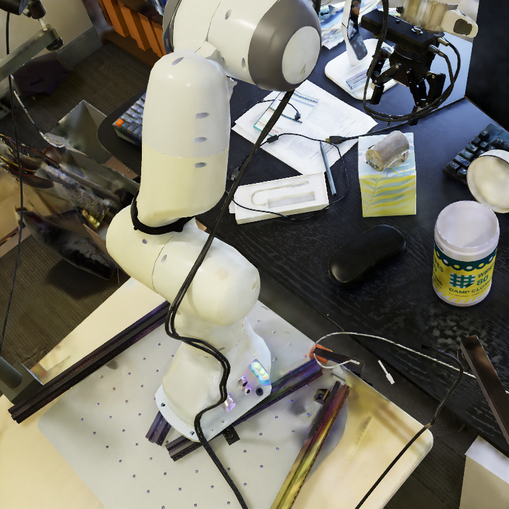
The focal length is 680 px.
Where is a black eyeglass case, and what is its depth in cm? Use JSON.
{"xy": [350, 261], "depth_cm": 132.9}
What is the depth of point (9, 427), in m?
1.293
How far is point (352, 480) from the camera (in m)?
1.112
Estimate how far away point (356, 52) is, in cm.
165.9
